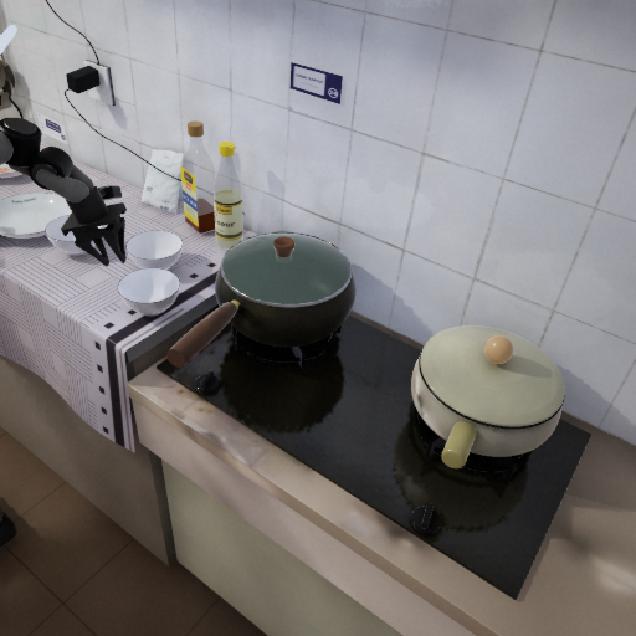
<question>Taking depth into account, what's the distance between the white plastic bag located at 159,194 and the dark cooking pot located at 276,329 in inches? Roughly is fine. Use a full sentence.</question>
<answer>The white plastic bag located at 159,194 and the dark cooking pot located at 276,329 sit about 23 inches from each other.</answer>
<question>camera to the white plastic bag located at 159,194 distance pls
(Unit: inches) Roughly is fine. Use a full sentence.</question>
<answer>Measured from the camera, the white plastic bag located at 159,194 is 56 inches away.</answer>
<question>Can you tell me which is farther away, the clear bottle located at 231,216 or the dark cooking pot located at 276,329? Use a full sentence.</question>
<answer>Looking at the clear bottle located at 231,216 and the dark cooking pot located at 276,329, the one further back is the clear bottle.</answer>
